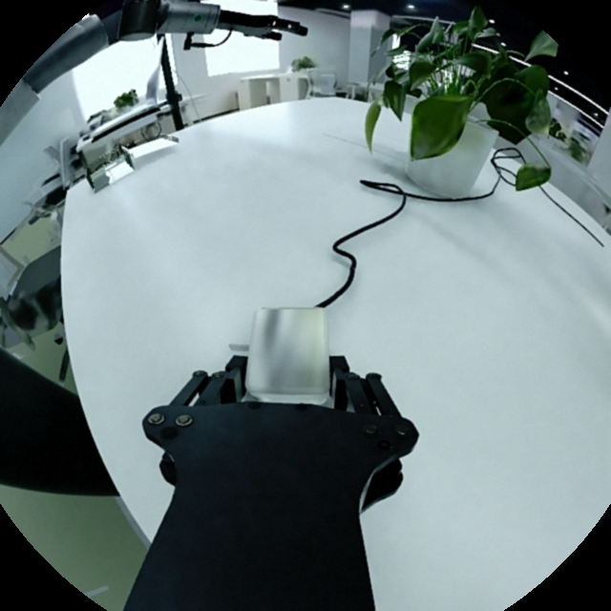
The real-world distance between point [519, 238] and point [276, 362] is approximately 38.5 centimetres.
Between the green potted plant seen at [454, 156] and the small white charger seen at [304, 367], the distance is 32.9 centimetres.
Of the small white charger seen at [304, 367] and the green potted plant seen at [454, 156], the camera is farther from the green potted plant.
